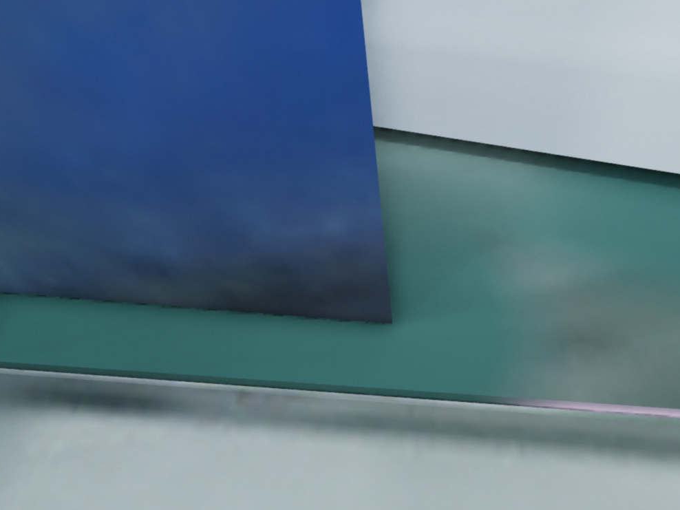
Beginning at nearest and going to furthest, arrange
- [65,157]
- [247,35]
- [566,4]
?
[247,35] < [65,157] < [566,4]

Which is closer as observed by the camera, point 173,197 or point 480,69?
point 173,197

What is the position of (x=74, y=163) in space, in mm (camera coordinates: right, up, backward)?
(-43, 15, -105)

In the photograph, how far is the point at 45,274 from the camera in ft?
0.436

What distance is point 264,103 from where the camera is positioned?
90mm

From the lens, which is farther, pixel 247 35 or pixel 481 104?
pixel 481 104

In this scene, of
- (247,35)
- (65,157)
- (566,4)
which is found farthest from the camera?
(566,4)

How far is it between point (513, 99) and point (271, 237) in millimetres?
65

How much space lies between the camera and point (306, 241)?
11.3 centimetres

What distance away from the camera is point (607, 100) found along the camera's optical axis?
0.136 meters

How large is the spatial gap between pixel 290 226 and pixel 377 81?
0.185ft

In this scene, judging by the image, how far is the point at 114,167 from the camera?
0.105 m

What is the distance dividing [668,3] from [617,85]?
1.7 cm

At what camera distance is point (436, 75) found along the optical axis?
5.70 inches

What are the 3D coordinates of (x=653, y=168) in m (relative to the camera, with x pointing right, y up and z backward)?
(0.068, 0.019, -0.145)

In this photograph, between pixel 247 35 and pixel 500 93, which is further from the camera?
pixel 500 93

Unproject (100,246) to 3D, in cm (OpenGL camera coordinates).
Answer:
(-4.6, 0.2, -12.2)

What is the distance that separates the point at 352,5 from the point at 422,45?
6.7cm

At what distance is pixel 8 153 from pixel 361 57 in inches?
2.44

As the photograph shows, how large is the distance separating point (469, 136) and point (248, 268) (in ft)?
0.213

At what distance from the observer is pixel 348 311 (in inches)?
5.04

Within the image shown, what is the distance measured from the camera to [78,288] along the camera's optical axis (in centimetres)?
13.5

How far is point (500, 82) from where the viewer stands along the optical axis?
14.1 cm
